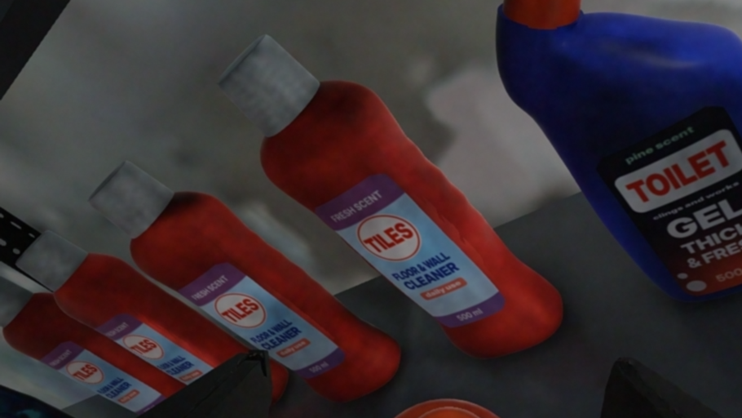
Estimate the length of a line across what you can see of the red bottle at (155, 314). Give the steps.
True size ≈ 6.6 cm
Opposite edges: (130, 351), (170, 294)
Apparent size = sqrt((170 - 130)^2 + (351 - 294)^2) = 70 px
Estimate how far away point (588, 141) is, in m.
0.252
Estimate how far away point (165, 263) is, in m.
0.378
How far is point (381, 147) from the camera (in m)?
0.292
